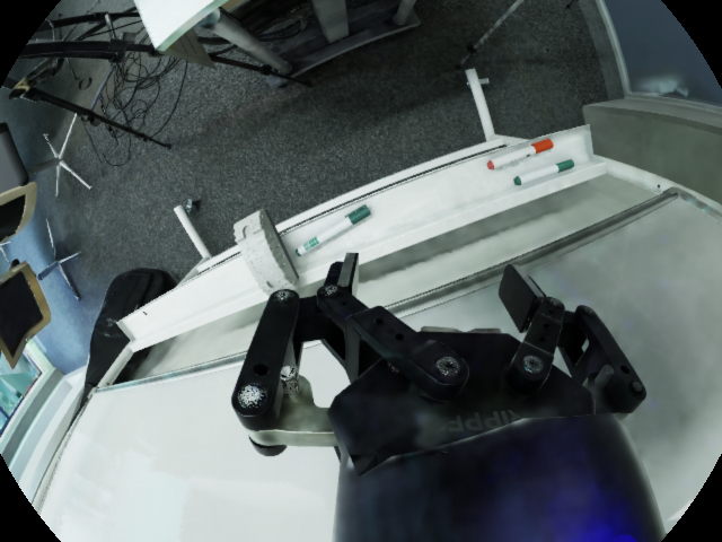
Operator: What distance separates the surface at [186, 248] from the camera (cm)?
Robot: About 119.1 cm from the camera.
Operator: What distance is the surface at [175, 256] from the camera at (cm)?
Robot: The camera is 121.1 cm from the surface at [175, 256].
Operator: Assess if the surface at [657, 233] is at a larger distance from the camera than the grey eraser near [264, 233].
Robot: Nope
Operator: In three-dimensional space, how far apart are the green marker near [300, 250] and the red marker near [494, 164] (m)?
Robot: I get 0.350 m.
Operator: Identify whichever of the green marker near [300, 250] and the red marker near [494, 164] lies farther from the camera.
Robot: the green marker
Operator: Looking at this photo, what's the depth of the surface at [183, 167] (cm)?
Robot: Around 99.6 cm.
